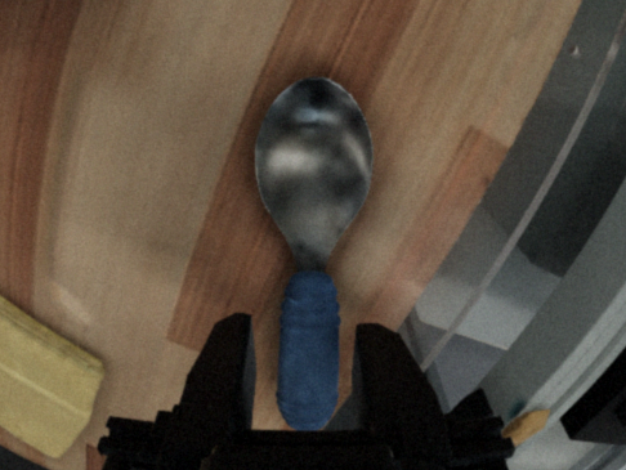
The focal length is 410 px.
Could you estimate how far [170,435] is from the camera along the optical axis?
7.7 cm

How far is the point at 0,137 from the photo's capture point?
0.358 feet

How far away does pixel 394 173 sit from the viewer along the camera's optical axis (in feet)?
0.390

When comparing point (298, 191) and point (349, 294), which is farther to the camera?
point (349, 294)

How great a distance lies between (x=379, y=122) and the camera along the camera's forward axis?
112 millimetres

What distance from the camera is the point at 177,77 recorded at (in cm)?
10.5

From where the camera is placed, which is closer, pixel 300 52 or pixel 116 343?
pixel 300 52

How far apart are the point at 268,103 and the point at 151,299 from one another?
81 mm

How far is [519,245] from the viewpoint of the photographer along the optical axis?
371mm

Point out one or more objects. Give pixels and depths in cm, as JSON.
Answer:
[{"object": "spoon", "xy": [335, 170], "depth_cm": 11.5}, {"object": "yellow folded cloth", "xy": [9, 347], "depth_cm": 14.0}]

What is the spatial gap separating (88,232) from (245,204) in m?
0.057

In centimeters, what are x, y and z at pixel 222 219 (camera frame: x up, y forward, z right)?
(0.5, 12.5, -2.8)

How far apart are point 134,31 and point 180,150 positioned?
3.8cm

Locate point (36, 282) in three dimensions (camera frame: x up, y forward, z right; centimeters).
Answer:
(-1.9, 13.5, -10.9)

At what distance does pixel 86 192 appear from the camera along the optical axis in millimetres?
119

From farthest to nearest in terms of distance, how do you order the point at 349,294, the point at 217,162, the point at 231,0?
the point at 349,294, the point at 217,162, the point at 231,0

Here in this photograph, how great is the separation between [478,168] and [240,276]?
0.084 metres

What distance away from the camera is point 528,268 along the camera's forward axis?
0.519 metres
